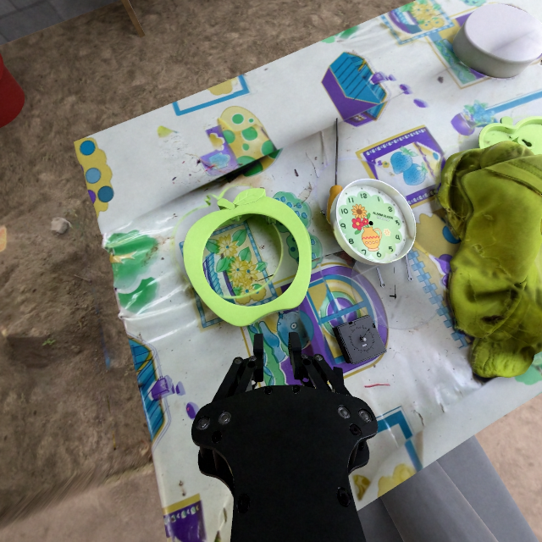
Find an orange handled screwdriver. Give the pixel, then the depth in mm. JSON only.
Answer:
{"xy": [333, 190], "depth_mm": 266}

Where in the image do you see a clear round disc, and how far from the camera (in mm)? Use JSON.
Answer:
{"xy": [368, 297], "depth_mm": 252}

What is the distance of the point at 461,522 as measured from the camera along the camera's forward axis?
1.234 feet

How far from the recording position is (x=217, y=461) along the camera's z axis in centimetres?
8.6

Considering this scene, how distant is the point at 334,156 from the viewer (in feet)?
0.973

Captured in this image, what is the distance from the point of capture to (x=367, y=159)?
0.951ft

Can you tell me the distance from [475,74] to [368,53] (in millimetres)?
180

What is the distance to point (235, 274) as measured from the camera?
0.866 feet

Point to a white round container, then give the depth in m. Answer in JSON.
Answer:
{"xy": [476, 44], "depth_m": 0.292}

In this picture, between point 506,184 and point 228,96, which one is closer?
point 506,184

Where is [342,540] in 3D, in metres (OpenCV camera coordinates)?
(0.022, 0.085, 0.058)

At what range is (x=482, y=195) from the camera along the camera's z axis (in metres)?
0.225

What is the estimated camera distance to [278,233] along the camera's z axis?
278mm

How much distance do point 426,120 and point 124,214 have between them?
19.52 inches

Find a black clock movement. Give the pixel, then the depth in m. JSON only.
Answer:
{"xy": [358, 345], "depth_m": 0.227}

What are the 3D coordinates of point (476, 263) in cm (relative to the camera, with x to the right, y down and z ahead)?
(26.3, -0.9, 23.6)

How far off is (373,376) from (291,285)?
0.512ft

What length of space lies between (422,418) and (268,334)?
0.673 ft

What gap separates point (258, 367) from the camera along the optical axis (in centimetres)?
12.7

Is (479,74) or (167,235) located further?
(479,74)

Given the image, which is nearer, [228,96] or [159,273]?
[159,273]
